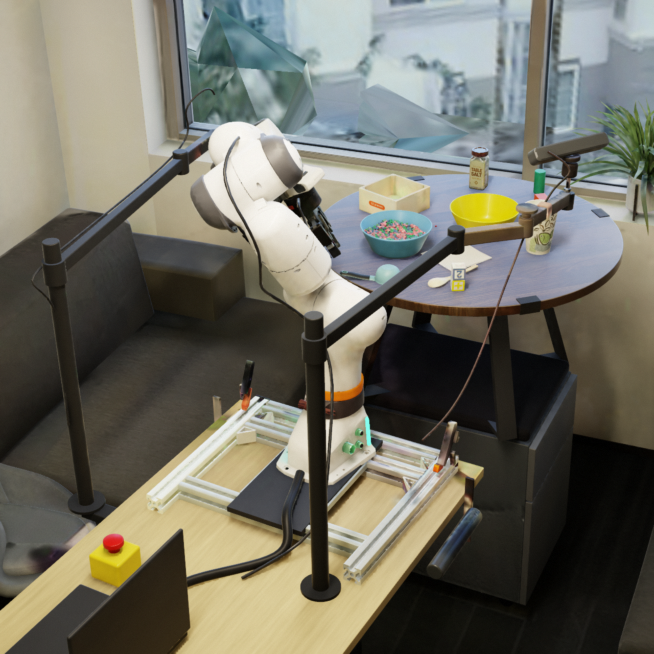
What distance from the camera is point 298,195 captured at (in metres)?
2.830

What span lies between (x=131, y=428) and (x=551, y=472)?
3.845 ft

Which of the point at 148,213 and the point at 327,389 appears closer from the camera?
the point at 327,389

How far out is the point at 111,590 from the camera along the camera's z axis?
7.712 feet

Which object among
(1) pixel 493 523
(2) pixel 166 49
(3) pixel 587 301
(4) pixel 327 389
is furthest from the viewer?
(2) pixel 166 49

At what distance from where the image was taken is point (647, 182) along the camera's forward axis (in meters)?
3.615

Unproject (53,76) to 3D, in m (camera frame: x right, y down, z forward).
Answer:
(-0.914, -0.839, 4.236)

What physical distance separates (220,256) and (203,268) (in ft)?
0.310

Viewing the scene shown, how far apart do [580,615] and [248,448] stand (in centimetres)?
122.4

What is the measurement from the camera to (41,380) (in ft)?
11.896

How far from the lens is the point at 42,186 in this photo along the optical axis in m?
4.306

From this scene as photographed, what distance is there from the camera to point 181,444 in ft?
11.504

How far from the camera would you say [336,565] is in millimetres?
2407

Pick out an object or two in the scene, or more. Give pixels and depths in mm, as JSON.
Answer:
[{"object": "blue bowl", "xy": [397, 247], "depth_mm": 3008}, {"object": "green potted plant", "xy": [643, 187], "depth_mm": 3528}, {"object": "spice jar", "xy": [476, 168], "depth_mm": 3379}, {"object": "emergency stop switch", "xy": [102, 564], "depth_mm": 2344}, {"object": "blue utensil", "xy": [385, 276], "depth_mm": 2928}]

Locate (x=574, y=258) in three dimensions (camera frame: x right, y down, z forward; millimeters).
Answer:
(595, -165, 3042)

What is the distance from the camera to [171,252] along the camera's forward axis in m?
4.151

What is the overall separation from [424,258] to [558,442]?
119.5 centimetres

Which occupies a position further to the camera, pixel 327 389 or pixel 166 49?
pixel 166 49
